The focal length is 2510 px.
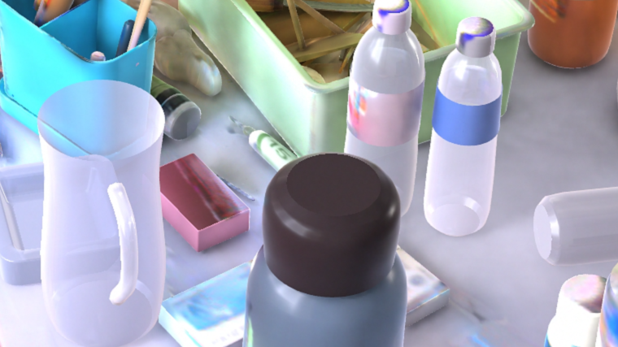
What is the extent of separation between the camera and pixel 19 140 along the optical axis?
90.51 inches

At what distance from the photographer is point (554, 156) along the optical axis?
231.6 cm

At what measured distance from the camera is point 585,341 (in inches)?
79.18

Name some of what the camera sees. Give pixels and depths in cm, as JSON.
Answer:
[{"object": "red packet", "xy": [205, 223], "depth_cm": 218.6}, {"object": "small tube", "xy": [277, 152], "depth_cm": 227.8}, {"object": "olive-brown pointed strip", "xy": [335, 41], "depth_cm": 237.2}, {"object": "big flask", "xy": [333, 213], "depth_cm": 188.9}]

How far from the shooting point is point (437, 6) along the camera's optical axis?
2.421 m

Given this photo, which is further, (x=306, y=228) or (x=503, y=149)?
(x=503, y=149)

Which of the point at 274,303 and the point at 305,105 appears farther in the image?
the point at 305,105

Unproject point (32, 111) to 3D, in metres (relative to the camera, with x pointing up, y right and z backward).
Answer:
(0.057, -0.253, -2.300)

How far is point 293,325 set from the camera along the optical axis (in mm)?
1934

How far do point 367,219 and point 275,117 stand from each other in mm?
434

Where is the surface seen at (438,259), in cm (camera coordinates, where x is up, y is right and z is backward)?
(-7.6, 11.4, -220.4)

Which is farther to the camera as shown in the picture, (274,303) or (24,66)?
(24,66)

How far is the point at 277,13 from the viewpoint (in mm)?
2439

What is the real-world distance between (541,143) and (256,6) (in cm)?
31.4

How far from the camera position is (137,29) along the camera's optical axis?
2.227 m

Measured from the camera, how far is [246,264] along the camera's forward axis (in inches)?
84.80

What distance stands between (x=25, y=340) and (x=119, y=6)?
0.329 metres

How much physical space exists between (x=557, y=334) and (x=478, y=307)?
0.144 m
